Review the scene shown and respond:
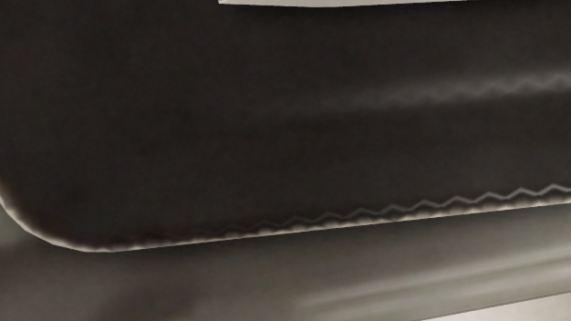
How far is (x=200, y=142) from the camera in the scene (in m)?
0.174

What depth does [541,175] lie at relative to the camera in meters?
0.172

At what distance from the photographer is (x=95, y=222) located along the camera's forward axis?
177 mm

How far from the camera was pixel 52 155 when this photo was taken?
174 mm

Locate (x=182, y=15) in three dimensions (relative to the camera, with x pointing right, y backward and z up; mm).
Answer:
(-18, -167, 26)

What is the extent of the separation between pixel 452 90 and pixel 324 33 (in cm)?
2.6

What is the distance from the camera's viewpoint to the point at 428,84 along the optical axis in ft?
0.553

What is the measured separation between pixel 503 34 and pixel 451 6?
0.035 ft

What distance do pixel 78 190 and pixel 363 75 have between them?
0.187ft

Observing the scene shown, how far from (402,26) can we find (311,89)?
2.0 centimetres

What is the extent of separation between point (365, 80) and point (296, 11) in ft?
0.058

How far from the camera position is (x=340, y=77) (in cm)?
16.9

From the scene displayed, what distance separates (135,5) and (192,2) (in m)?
0.010

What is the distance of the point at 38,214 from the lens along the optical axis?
177 mm

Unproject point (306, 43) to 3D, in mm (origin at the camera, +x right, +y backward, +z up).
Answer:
(4, -167, 21)

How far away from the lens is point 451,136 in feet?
0.561

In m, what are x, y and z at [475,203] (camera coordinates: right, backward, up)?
(0.036, -0.174, -0.008)

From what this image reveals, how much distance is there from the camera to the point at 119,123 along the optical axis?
6.80 inches
